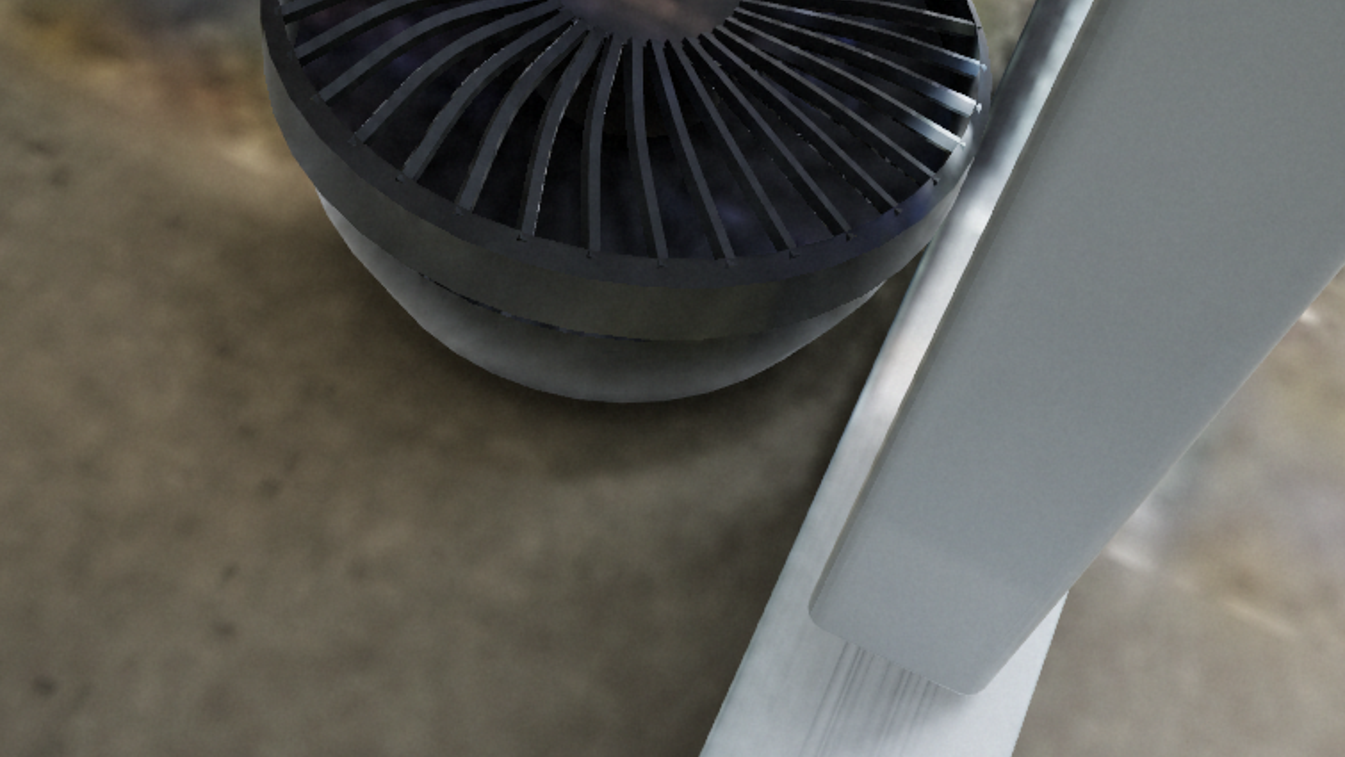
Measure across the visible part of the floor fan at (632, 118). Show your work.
Real size ≈ 19.6 cm
Edge pixels: (276, 118), (988, 118)
Size in the image = 988 − 276 = 712 px
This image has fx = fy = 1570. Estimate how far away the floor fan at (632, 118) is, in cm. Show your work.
Depth = focal length × real size / size in the image = 1570 × 19.6 / 712 = 43.2 cm
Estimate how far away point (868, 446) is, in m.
0.432
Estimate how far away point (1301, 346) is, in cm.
50.4
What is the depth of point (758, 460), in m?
0.469
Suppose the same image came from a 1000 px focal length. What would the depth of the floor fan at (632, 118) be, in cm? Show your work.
Depth = focal length × real size / size in the image = 1000 × 19.6 / 712 = 27.5 cm
